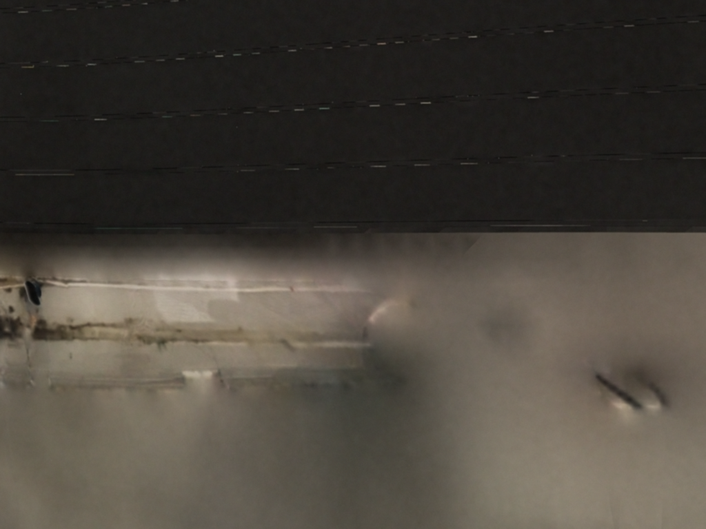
- 3D dist point (277, 219) to point (278, 506): 0.49 m
- 3D dist point (23, 71) to point (697, 142): 1.27 m
- 3D dist point (57, 421) to point (172, 526): 0.29 m
- point (172, 526) distance from lens: 4.05 m
- lens-to-point (277, 219) distance: 3.81 m
- measured depth of point (697, 142): 3.34 m
- sensor-to-point (57, 421) distance: 4.15 m
- depth to point (23, 71): 4.03 m
